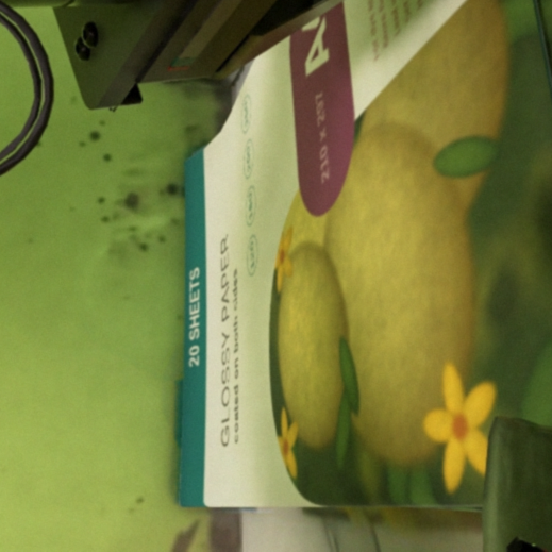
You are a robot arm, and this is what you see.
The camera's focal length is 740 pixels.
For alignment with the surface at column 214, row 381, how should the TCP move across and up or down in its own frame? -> 0.1in right, 4.7in down.
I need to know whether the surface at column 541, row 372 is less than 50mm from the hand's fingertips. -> Nope.
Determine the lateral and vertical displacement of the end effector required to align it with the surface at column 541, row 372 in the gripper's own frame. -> 2.6in right, 0.8in down.
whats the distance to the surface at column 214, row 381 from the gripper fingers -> 13.8in.
